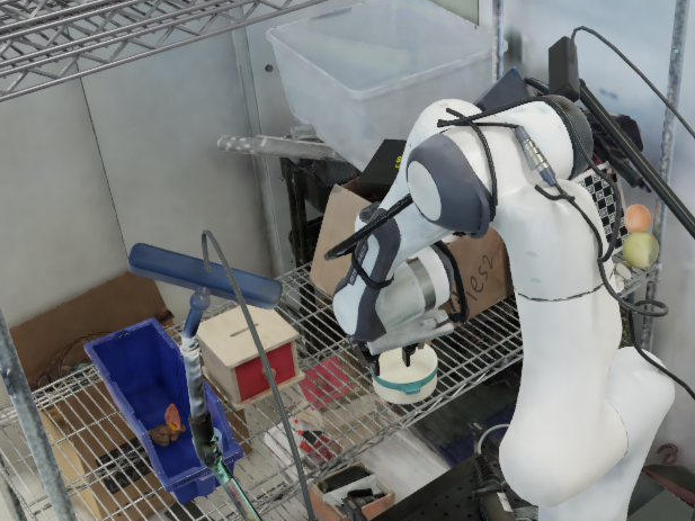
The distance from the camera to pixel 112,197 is 2.6 m.
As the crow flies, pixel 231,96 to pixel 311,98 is 0.3 m.
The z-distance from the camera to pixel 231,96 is 2.7 m.
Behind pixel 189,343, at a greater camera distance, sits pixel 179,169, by 1.5 m.
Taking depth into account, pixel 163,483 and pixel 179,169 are 1.2 m apart.
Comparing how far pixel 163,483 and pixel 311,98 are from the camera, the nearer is pixel 163,483.
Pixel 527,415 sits 1.1 m from the camera.
